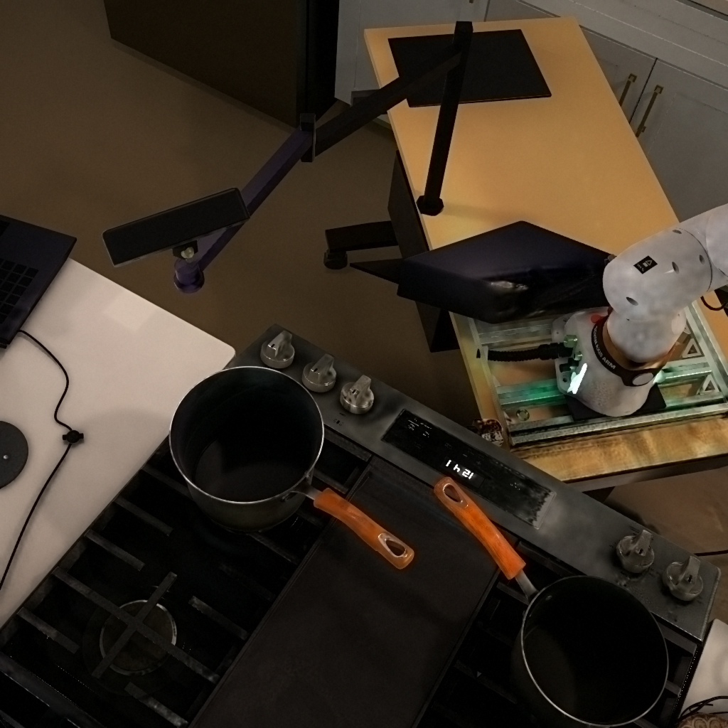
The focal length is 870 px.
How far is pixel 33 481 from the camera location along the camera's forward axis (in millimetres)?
1194

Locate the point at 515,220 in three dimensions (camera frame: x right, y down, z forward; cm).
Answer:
(31.0, -29.6, 177.9)

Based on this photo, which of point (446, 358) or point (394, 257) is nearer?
point (446, 358)

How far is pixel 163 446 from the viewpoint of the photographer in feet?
3.995

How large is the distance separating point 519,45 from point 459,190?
510 millimetres

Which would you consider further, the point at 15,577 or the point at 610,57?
the point at 610,57

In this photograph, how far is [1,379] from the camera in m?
1.277

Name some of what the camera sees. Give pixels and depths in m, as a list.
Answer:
- range knob (630, 553): 1.171 m
- thin black power cable (70, 437): 1.221 m
- black stove grate (61, 568): 1.114 m
- large dark pot (251, 417): 1.216 m

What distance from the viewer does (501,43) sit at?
2069 millimetres

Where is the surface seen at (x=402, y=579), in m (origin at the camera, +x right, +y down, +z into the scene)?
(0.051, 0.282, 1.130)

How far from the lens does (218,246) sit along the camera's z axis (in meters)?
1.177

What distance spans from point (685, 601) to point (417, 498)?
385mm

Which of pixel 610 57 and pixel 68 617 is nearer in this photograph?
pixel 68 617

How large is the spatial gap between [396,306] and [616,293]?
4.469 ft

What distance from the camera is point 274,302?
8.263 ft

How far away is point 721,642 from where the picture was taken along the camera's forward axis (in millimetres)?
1139

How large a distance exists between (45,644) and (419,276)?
0.839 m

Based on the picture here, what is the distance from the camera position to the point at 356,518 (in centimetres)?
99.1
